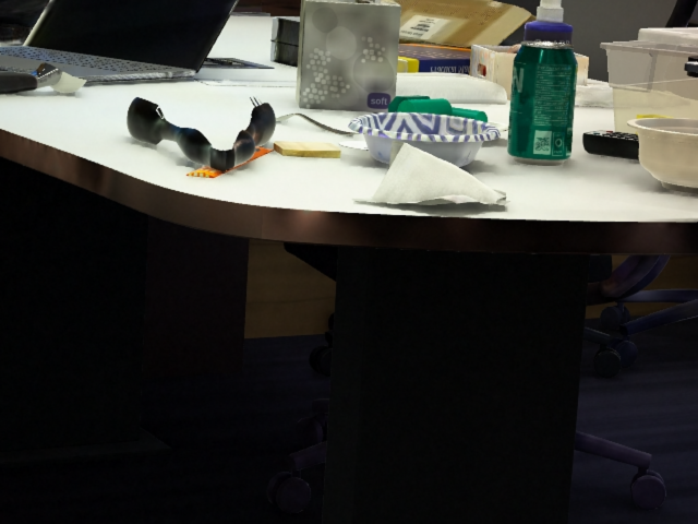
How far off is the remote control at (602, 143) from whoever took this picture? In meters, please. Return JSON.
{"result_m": 2.15}

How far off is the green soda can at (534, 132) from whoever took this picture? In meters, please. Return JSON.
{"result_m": 2.04}

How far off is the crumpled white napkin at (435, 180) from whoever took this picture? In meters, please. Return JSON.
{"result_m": 1.74}

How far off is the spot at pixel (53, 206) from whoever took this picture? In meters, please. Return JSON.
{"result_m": 3.49}

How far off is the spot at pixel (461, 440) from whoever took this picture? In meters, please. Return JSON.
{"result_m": 2.35}

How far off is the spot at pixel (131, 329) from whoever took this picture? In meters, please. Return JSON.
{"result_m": 3.61}

